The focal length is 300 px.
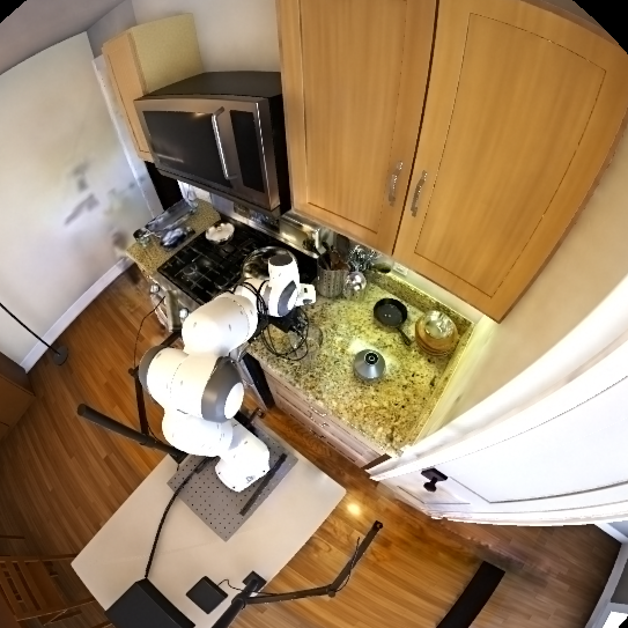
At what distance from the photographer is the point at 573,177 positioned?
14.32 inches

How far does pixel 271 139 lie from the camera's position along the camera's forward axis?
73.4 cm

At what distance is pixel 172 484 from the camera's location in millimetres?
943

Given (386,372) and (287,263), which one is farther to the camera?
(386,372)

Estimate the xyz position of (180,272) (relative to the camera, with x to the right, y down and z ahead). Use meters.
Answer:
(-0.705, -0.231, 1.470)

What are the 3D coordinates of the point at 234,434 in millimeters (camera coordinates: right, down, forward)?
(-208, 314, 715)

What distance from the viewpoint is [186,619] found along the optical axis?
61.2cm

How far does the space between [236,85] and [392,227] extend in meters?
0.70

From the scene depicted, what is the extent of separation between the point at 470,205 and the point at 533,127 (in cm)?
23.8

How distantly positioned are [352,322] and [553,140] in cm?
105.8

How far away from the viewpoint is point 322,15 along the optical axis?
41.5 centimetres

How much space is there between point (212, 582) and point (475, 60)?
162.3cm

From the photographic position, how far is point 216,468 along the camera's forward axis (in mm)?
981

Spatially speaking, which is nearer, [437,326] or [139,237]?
[437,326]

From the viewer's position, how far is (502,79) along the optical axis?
13.30 inches

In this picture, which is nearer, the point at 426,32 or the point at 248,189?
the point at 426,32

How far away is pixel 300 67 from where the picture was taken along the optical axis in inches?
21.52
